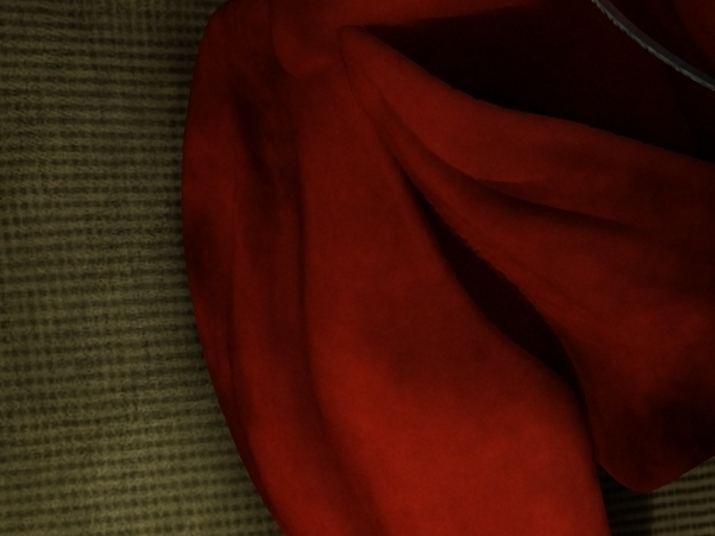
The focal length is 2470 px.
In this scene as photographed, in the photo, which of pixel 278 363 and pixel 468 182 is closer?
pixel 468 182

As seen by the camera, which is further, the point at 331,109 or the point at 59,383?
the point at 59,383

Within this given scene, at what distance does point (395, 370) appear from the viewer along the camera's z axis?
0.972 meters

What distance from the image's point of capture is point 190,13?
3.723ft

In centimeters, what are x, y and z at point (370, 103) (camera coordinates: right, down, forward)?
(0.5, -6.2, 93.9)

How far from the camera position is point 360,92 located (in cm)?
94.2

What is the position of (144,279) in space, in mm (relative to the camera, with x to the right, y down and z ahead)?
(-94, 5, 1088)

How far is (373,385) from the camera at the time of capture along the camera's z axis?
0.977m

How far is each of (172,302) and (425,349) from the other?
16.9cm

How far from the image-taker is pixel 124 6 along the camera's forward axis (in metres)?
1.115

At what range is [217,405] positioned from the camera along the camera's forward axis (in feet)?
3.617

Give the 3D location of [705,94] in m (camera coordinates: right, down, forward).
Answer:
(0.128, -0.064, 0.910)

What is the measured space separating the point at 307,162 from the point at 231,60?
64 millimetres

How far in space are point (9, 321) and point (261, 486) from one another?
130mm

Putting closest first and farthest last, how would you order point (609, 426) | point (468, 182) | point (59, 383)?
point (468, 182) < point (609, 426) < point (59, 383)

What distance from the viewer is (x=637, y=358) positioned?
95.5 centimetres

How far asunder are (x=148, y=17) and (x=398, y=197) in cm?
22.4

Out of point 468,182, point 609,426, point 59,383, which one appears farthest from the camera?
point 59,383

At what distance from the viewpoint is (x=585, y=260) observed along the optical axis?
91.6cm

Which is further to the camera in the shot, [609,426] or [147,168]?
[147,168]

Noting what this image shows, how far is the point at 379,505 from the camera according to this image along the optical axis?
1004 mm

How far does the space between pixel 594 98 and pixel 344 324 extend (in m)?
0.133

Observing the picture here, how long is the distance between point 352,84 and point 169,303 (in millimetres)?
190
